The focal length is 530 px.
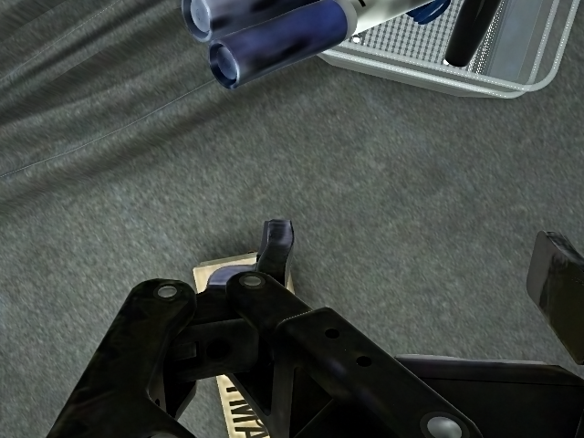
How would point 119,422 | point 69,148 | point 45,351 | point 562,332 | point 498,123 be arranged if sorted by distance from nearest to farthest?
point 119,422 < point 562,332 < point 498,123 < point 69,148 < point 45,351

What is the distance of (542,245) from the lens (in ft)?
0.519

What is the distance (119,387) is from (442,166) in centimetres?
24.7

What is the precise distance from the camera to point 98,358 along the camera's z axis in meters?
0.093

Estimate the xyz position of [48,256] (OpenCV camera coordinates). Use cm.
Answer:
(-15.1, 2.3, 32.8)

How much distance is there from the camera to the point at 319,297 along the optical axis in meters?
0.314

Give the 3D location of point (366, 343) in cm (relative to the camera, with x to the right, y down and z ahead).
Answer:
(1.3, 2.2, 9.3)

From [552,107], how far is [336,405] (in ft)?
0.849

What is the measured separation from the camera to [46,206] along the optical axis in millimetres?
323

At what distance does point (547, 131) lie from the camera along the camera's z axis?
29.2 centimetres

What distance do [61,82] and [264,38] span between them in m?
0.180

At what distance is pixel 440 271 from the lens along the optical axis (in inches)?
12.06

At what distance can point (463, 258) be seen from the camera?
304 mm

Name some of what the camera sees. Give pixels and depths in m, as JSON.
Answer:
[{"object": "clear container", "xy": [435, 79], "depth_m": 0.217}, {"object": "marker", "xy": [258, 44], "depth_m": 0.163}]

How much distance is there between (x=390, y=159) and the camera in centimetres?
30.1

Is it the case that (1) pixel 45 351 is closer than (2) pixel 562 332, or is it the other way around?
(2) pixel 562 332

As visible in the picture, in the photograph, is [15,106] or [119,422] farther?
[15,106]

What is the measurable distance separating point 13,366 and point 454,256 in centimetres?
28.4
